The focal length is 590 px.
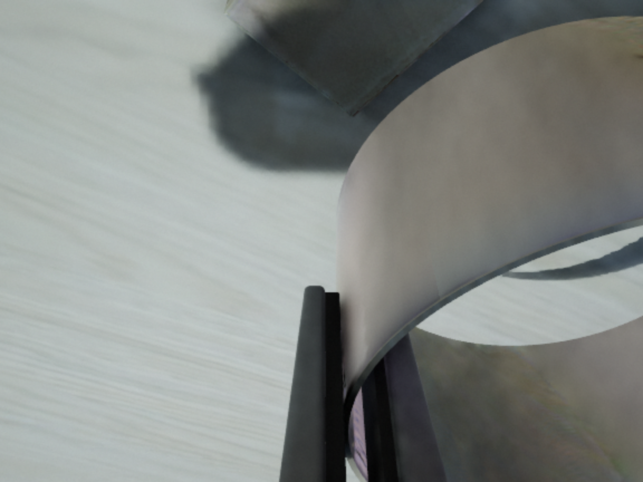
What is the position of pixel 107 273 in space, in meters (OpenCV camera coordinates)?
(-0.083, 0.013, 0.230)

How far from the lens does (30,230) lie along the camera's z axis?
8.45 inches

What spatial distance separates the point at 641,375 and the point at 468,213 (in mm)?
116

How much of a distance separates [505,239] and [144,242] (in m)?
0.160

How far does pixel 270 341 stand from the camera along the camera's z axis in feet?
0.851

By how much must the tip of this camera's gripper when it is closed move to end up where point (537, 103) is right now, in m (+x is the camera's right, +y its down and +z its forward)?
(0.032, -0.046, -0.026)

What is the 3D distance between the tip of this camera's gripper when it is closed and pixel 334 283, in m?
0.101

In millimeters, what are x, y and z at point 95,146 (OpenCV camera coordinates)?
(-71, -30, 188)

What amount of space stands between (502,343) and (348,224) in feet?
0.494

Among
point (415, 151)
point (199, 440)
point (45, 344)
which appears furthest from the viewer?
point (199, 440)

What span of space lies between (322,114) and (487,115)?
0.249 feet

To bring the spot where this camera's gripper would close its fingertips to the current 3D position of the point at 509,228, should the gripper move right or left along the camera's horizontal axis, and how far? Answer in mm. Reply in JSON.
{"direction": "right", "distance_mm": 22}

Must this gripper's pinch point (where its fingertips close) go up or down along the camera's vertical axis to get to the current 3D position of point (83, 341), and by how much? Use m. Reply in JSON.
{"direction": "down", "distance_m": 0.022}

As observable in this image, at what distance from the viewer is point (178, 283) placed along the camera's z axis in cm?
23.4

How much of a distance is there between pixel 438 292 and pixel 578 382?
0.386 feet

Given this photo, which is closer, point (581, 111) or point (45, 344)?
point (581, 111)

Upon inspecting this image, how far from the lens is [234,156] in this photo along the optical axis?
18.9cm

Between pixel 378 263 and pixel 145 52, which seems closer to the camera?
pixel 378 263

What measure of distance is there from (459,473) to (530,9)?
0.405 feet

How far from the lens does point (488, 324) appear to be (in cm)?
24.7

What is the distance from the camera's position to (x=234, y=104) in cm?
17.6

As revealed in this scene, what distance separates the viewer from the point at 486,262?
0.283 ft

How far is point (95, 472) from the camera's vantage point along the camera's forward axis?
356 mm

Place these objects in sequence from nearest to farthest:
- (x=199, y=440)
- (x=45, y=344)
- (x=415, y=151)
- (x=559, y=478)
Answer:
(x=415, y=151)
(x=559, y=478)
(x=45, y=344)
(x=199, y=440)

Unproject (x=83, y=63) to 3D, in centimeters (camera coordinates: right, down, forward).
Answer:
(-6.7, -5.0, 16.8)

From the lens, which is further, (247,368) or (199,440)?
(199,440)

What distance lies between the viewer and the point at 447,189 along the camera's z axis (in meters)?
0.103
